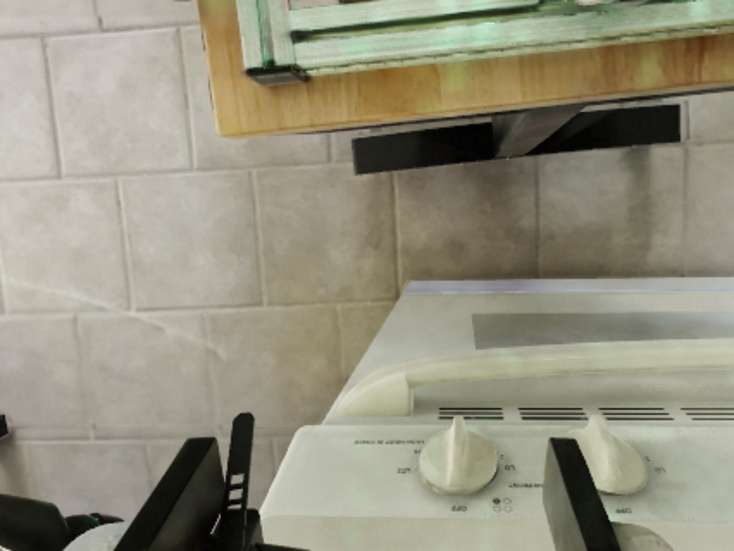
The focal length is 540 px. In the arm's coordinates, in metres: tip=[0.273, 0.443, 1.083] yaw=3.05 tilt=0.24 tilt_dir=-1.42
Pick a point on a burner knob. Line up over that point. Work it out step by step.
Burner knob: at (447, 464)
Spot straight below the gripper: (449, 234)
Offset right in the image ≈ 0.013 m
Offset up in the image ≈ -0.091 m
Image right, in the arm's axes = (cos(yaw), sin(yaw)) = (cos(3.05), sin(3.05)) = (-0.996, 0.091)
Image up, in the arm's axes = (-sin(yaw), cos(yaw)) = (-0.091, -0.996)
Move = offset right * image right + offset up * image up = 0.013 * (-0.996, 0.091) + (-0.091) * (-0.091, -0.996) = (-0.005, 0.092) m
Target = tip + move = (0.273, 0.443) + (-0.005, 0.092) = (0.268, 0.535) m
Length of the move = sqrt((-0.005)^2 + 0.092^2) = 0.092 m
Lined up before moving (within 0.02 m)? 0.092 >= 0.02, so no
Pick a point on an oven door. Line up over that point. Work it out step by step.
Oven door: at (669, 353)
Spot straight below the gripper: (449, 234)
Offset right in the image ≈ 0.173 m
Offset up in the image ≈ -0.042 m
Image right, in the arm's axes = (cos(yaw), sin(yaw)) = (cos(3.05), sin(3.05)) = (-0.996, 0.091)
Image up, in the arm's axes = (-sin(yaw), cos(yaw)) = (-0.091, -0.996)
Move = offset right * image right + offset up * image up = 0.173 * (-0.996, 0.091) + (-0.042) * (-0.091, -0.996) = (-0.168, 0.058) m
Target = tip + move = (0.273, 0.443) + (-0.168, 0.058) = (0.105, 0.501) m
Length of the move = sqrt((-0.168)^2 + 0.058^2) = 0.178 m
Lined up before moving (within 0.02 m)? 0.178 >= 0.02, so no
